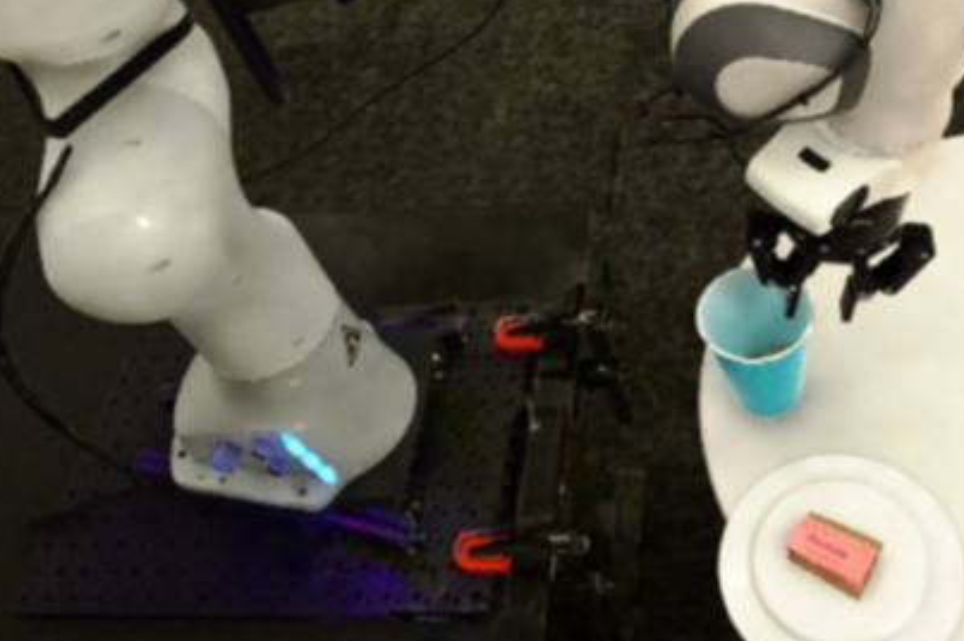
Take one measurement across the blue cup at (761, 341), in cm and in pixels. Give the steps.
True size ≈ 8.8 cm
Opposite edges: (698, 330), (805, 350)
Size in pixels = sqrt((805 - 698)^2 + (350 - 330)^2) = 109 px
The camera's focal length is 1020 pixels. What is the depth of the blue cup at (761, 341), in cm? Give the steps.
Depth = focal length * true size / size in pixels = 1020 * 8.8 / 109 = 82.3 cm
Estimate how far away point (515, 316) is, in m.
1.01
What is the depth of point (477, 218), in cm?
113.6
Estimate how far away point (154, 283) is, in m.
0.58
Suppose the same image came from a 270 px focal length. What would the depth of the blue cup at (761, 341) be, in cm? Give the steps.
Depth = focal length * true size / size in pixels = 270 * 8.8 / 109 = 21.8 cm
